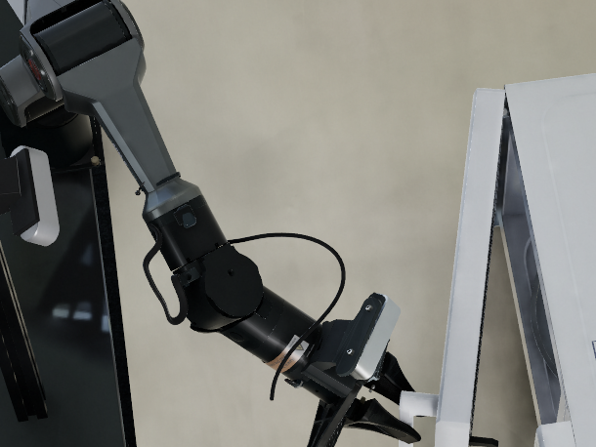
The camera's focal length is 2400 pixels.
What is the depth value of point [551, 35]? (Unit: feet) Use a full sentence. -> Point [551, 35] lies at roughly 8.6 feet from the camera.
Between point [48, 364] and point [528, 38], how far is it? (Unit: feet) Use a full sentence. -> Taking depth into account, point [528, 38] and point [48, 364] are 2.1 feet apart.
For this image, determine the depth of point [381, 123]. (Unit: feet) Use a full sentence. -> Relative to the camera, point [381, 123] sits at a depth of 8.5 feet.
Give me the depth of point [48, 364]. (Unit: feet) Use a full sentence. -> Looking through the camera, point [48, 364] is about 8.0 feet away.
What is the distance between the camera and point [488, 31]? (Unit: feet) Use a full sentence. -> Point [488, 31] has a depth from the camera of 8.6 feet.
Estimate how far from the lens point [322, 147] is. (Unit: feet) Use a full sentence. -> The camera is separated from point [322, 147] by 8.4 feet.
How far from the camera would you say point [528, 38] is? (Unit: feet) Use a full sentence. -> Point [528, 38] lies at roughly 8.6 feet from the camera.
